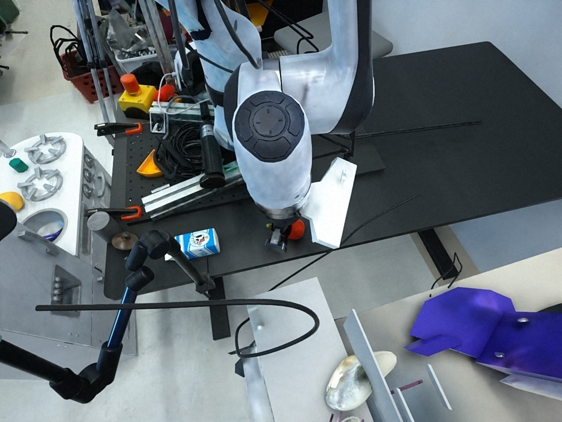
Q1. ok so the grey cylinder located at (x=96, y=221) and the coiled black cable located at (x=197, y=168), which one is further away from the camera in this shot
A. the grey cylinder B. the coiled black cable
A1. B

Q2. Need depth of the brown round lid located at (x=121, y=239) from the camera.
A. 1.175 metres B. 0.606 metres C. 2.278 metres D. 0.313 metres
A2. B

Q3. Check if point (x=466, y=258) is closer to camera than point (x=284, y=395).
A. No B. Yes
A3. A

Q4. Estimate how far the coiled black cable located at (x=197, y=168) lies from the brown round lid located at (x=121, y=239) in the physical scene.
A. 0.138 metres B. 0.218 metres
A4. B

